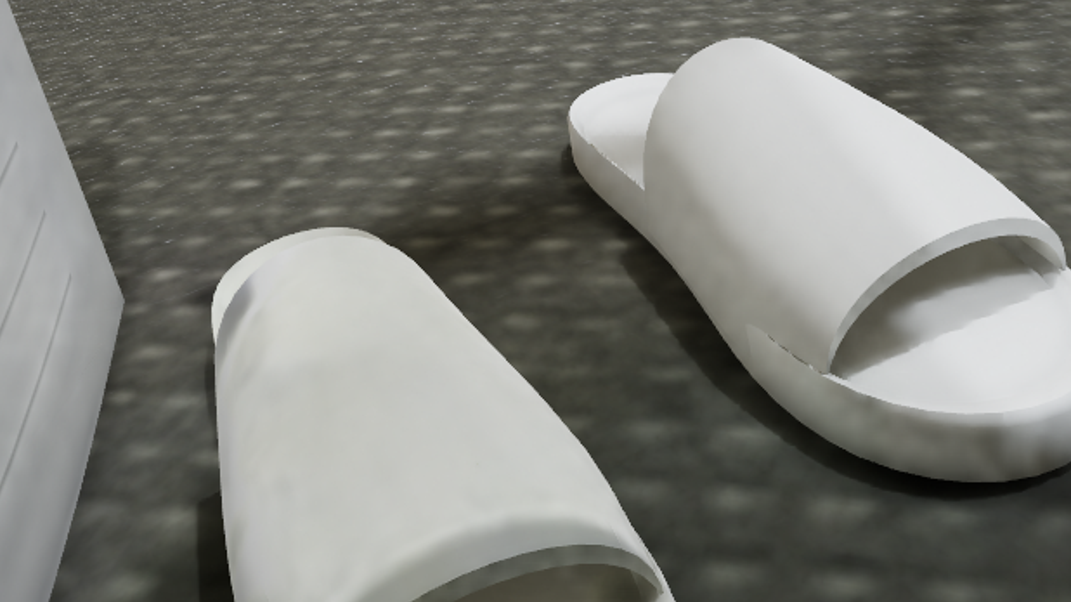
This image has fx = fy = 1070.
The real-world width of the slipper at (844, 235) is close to 9.6 centimeters.
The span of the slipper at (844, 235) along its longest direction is 17.4 centimeters.
